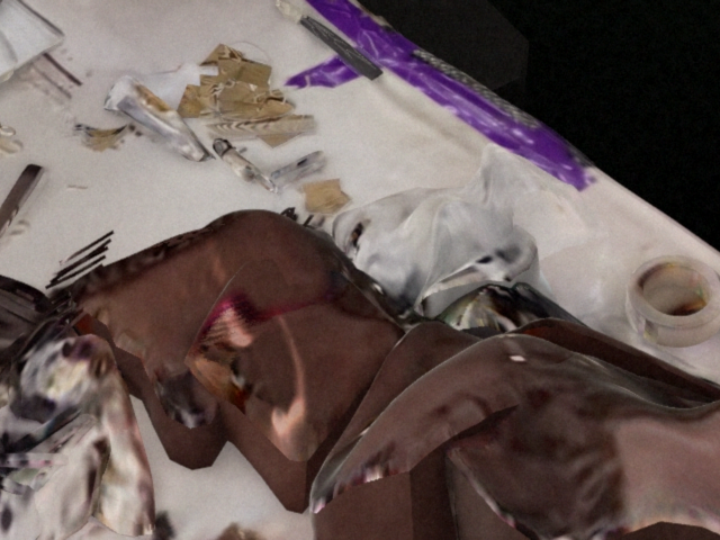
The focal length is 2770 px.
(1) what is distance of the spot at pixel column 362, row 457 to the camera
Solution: 9.9 ft.
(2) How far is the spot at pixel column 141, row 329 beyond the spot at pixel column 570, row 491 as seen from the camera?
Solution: 1.6 ft.
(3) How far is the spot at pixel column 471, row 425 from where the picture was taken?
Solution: 9.8 ft.
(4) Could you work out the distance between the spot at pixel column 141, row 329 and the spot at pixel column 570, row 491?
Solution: 2.3 ft.
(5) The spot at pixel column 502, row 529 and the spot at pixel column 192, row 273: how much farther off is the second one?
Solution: 1.8 ft.
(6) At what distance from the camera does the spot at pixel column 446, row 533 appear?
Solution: 9.9 ft.
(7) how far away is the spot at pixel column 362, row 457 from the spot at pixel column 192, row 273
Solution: 1.6 ft.
